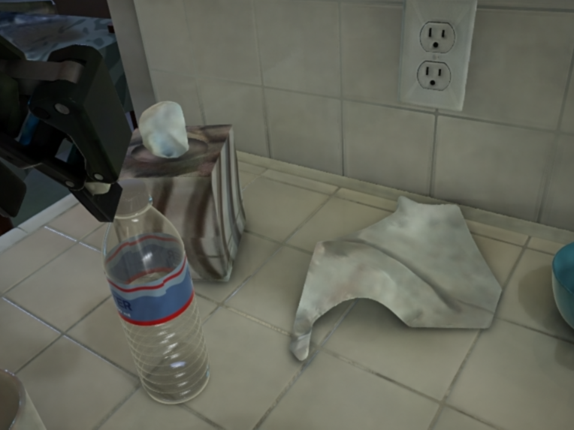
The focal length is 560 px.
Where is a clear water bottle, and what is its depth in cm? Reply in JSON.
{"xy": [165, 335], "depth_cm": 41.6}
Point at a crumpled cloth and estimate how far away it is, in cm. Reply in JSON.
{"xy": [436, 261], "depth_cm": 54.9}
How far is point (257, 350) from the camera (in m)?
0.501
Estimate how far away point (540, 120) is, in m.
0.525
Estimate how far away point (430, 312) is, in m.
0.503
